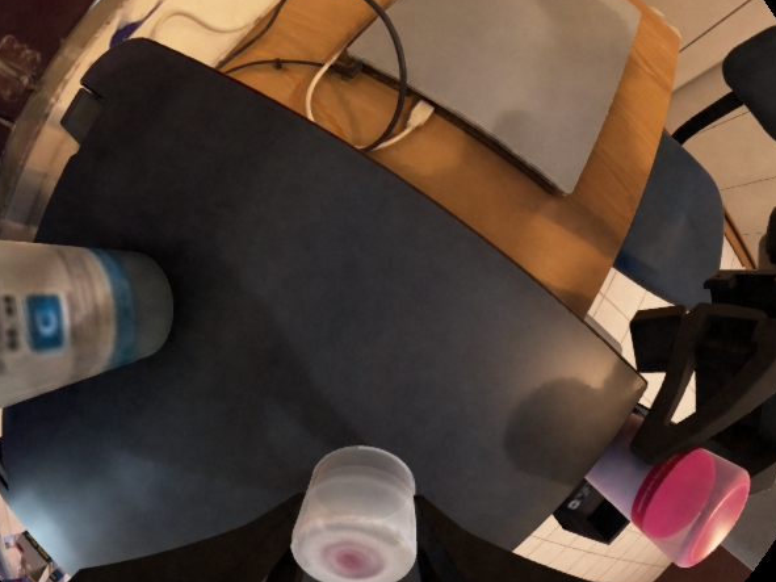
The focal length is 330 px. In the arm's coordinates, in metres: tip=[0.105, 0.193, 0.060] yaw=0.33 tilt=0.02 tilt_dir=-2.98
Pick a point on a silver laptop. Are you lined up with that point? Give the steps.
Silver laptop: pixel (479, 42)
Going straight down, the gripper lands at: (361, 491)
Gap right in the image: about 0.105 m
Gap up in the image: about 0.297 m
Image right, in the arm's axes = (cos(yaw), sin(yaw)) = (cos(0.33), sin(0.33)) = (0.946, 0.324)
Image up, in the arm's axes = (-sin(yaw), cos(yaw)) = (-0.324, 0.946)
Move = gap right * image right + gap up * image up = 0.105 * (0.946, 0.324) + 0.297 * (-0.324, 0.946) = (0.003, 0.315) m
New position = tip + move = (0.105, 0.193) + (0.003, 0.315) = (0.108, 0.508) m
Distance to move = sqrt(0.003^2 + 0.315^2) = 0.315 m
Lined up (within 0.02 m)? 0.315 >= 0.02, so no
